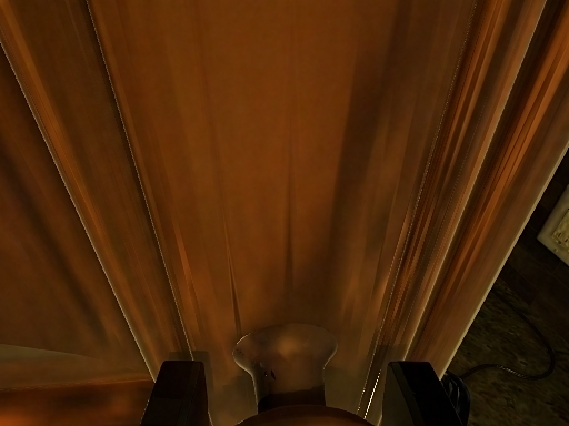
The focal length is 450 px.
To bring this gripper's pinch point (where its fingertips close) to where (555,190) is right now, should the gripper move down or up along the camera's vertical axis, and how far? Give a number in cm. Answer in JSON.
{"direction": "up", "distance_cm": 6.8}

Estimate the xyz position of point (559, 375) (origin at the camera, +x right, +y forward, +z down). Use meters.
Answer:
(0.431, 0.703, 0.255)

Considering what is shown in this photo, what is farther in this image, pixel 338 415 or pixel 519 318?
pixel 519 318

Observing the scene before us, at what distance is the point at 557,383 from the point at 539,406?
55mm

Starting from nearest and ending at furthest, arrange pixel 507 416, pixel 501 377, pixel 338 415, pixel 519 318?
pixel 338 415 < pixel 507 416 < pixel 501 377 < pixel 519 318

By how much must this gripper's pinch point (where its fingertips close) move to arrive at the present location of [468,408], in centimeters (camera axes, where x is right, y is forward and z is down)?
(19.7, 40.7, 17.9)

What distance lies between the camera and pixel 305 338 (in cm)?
7.5

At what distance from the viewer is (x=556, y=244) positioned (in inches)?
27.26

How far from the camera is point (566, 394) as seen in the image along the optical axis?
0.682m

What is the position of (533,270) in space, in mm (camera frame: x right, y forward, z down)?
(421, 757, 96)

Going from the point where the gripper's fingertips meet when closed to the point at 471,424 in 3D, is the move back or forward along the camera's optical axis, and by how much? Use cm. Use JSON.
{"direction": "forward", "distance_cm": 57.1}

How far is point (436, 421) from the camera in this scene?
6.2cm

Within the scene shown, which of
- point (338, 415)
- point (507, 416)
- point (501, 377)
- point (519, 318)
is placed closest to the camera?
point (338, 415)

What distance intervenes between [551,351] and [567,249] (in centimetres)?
17.8

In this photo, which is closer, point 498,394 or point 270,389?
point 270,389

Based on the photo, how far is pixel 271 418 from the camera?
61 millimetres

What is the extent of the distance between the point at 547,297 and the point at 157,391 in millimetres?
829

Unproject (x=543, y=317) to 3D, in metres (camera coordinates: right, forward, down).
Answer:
(0.444, 0.769, 0.180)

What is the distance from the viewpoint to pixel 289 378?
0.235 feet

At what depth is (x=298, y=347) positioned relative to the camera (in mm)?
75

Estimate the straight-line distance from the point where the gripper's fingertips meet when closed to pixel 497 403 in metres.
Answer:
0.717

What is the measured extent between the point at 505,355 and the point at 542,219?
0.748ft

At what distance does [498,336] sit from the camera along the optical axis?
751mm

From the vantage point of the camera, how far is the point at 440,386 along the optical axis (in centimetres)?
6.8

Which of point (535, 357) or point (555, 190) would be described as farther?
point (535, 357)

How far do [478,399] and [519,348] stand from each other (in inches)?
4.94
